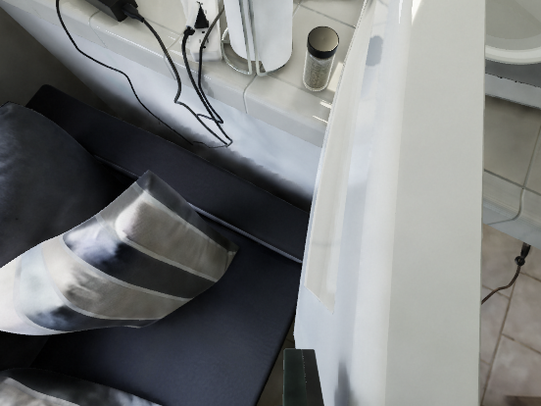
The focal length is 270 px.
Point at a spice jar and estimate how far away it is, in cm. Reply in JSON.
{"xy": [323, 67], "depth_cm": 39.9}
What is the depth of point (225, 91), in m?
0.47
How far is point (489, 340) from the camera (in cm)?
123.0
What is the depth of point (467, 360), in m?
0.09
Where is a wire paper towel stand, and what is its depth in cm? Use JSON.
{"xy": [223, 41], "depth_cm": 46.6}
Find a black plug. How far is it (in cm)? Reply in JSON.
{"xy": [198, 13], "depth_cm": 42.4}
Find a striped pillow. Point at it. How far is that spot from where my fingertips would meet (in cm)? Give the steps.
Where the fingertips would meet: at (300, 373), depth ~ 10.9 cm
Striped pillow: at (96, 278), depth ~ 52.2 cm
Ahead = object depth - fingertip depth = 52.2 - 10.9 = 41.3 cm
Right of the fingertips ~ -36.7 cm
Down from the fingertips ~ 8.8 cm
Total distance = sqrt(ahead**2 + right**2 + down**2) = sqrt(41.3**2 + (-36.7)**2 + 8.8**2) = 55.9 cm
